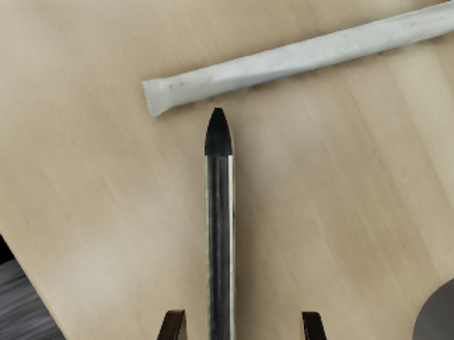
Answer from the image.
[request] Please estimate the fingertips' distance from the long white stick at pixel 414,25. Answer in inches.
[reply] 7.5 inches
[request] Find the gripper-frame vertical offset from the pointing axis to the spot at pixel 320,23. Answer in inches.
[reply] 4.9 inches up
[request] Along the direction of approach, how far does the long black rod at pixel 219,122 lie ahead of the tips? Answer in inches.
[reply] 3.0 inches
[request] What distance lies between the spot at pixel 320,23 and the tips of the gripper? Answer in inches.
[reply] 7.2 inches
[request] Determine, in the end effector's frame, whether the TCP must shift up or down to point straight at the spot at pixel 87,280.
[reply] down
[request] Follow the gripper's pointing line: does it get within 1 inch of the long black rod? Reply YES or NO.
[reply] NO
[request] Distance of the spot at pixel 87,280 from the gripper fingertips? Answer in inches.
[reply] 5.8 inches
